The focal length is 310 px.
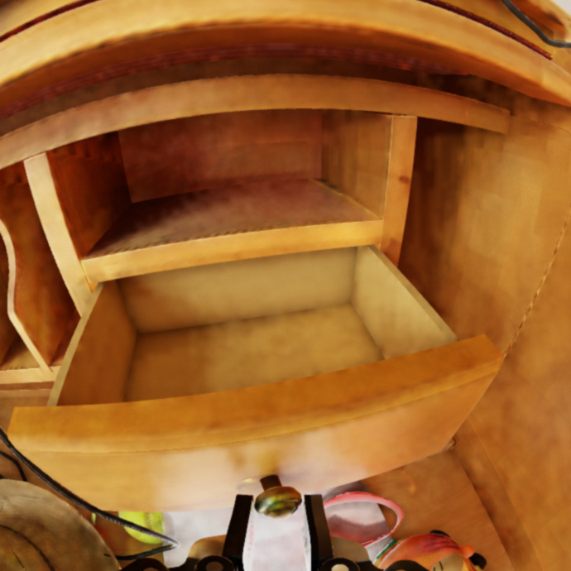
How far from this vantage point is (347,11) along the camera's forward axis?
7.1 centimetres

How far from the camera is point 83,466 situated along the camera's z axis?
83mm

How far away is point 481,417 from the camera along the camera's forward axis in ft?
0.789

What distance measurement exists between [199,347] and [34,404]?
36.6 centimetres

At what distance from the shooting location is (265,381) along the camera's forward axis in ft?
0.618

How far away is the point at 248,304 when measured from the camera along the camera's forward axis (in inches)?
9.16

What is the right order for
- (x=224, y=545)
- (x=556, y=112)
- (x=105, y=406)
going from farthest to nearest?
1. (x=556, y=112)
2. (x=105, y=406)
3. (x=224, y=545)

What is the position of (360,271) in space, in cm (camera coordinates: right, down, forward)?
(5.6, -1.1, 22.6)

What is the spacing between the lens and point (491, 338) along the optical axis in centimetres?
22.3

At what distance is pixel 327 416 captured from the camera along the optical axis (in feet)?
0.304

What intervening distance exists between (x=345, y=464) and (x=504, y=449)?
210 mm

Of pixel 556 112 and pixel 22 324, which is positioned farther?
pixel 22 324

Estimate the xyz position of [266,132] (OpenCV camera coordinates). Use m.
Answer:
(-0.019, -0.145, 0.267)

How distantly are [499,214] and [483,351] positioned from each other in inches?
5.98

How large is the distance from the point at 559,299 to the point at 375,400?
0.572ft

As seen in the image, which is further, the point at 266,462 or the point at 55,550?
the point at 55,550

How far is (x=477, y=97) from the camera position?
0.623 feet
